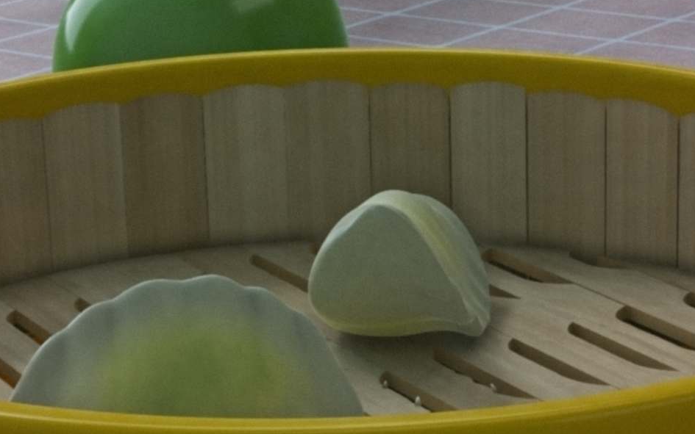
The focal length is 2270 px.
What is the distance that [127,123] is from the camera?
46.4cm

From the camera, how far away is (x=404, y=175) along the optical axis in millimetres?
474

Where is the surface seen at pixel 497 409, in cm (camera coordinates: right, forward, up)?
(1.8, 27.4, -2.3)

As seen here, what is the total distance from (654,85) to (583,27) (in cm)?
35.5

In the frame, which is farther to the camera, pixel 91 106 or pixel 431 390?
pixel 91 106

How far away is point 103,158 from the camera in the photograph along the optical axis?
46.3 centimetres

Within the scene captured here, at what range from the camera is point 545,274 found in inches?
17.93

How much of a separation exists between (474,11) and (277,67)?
37.0cm

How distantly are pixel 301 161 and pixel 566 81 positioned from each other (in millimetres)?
59

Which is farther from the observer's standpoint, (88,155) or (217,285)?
(88,155)

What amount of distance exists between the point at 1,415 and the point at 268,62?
0.199 metres

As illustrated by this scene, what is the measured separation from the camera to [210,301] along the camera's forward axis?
1.161 feet

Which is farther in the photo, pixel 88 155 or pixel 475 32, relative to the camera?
pixel 475 32

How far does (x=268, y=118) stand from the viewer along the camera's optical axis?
0.471 meters

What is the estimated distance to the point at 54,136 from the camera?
457 millimetres

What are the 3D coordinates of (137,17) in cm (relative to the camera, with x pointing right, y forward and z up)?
(-5.2, 55.7, 4.9)

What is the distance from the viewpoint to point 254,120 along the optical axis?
18.54 inches
